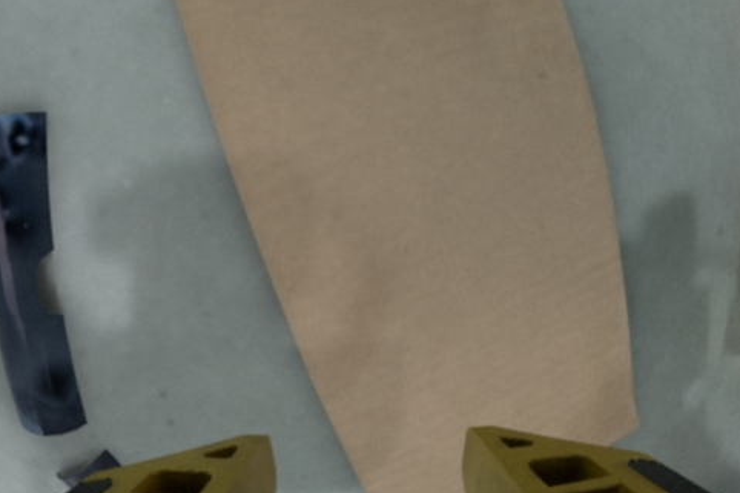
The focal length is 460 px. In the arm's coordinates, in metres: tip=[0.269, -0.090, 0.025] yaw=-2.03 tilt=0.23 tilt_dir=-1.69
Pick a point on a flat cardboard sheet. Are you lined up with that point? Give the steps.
Flat cardboard sheet: at (415, 287)
Going straight down, the gripper lands at: (319, 322)
Offset right in the picture: about 0.034 m
Offset up in the picture: about 0.009 m
Picture right, in the arm's axes = (cos(yaw), sin(yaw)) = (cos(-2.03), sin(-2.03)) = (-0.443, -0.896)
Picture up, in the arm's axes = (-sin(yaw), cos(yaw)) = (0.896, -0.443)
Move = offset right * picture right + offset up * picture up = 0.034 * (-0.443, -0.896) + 0.009 * (0.896, -0.443) = (-0.007, -0.034) m
New position = tip + move = (0.269, -0.090) + (-0.007, -0.034) = (0.262, -0.124) m
Length of the move = sqrt((-0.007)^2 + (-0.034)^2) = 0.035 m
Lined up (within 0.02 m)? 0.035 >= 0.02, so no
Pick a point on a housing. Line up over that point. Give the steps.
Housing: at (48, 375)
Going straight down, the gripper lands at: (319, 322)
Offset right in the picture: about -0.102 m
Offset up in the picture: about -0.009 m
Picture right, in the arm's axes = (cos(yaw), sin(yaw)) = (cos(-2.03), sin(-2.03)) = (-0.443, -0.896)
Picture up, in the arm's axes = (-sin(yaw), cos(yaw)) = (0.896, -0.443)
Move = offset right * picture right + offset up * picture up = -0.102 * (-0.443, -0.896) + (-0.009) * (0.896, -0.443) = (0.037, 0.095) m
New position = tip + move = (0.269, -0.090) + (0.037, 0.095) = (0.306, 0.005) m
Length of the move = sqrt(0.037^2 + 0.095^2) = 0.102 m
Lined up before the move (within 0.02 m)? 0.102 >= 0.02, so no
